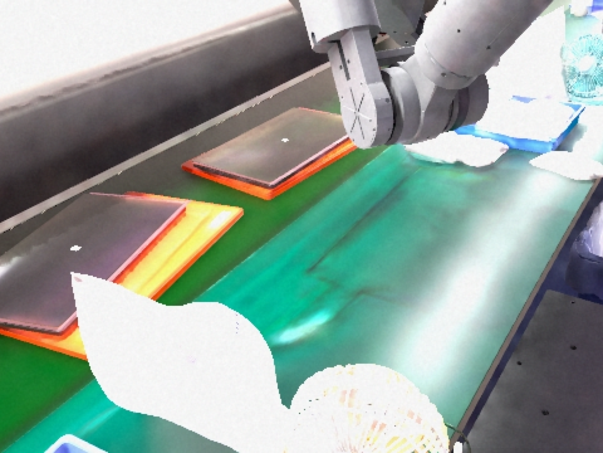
A string stretched from the orange board at (168,248) to the spot at (598,53) would measure one hundred four centimetres.
A string stretched from the closed grey laptop at (302,131) to the white bag at (229,381) would measure eighty-six centimetres.
A string stretched from the spot at (338,394) to the spot at (591,176) would measure seventy-seven centimetres.
A string stretched from the spot at (207,154) to the spot at (410,346) would measure sixty-seven centimetres.
A string stretched from the spot at (135,407) to the spot at (509,189) would measure seventy-six centimetres.
From the camera's viewpoint, the farther of the spot at (598,53) and the white bag at (229,381) is the spot at (598,53).
Relative to the camera, the closed grey laptop at (302,131) sits at a depth of one hundred twenty-five centimetres.
